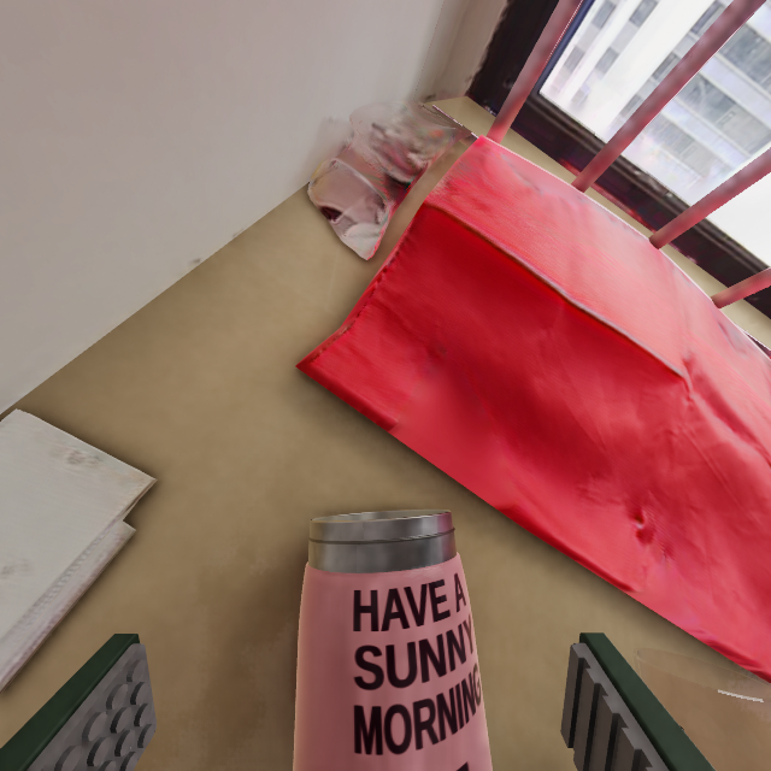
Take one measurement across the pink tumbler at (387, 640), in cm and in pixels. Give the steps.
Physical size ~ 7.6 cm
Endpoints: (297, 640), (475, 640)
Apparent size = 475 - 297 = 178 px
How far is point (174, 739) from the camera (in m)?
0.14
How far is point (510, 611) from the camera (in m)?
0.21
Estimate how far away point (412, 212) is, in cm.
33.2
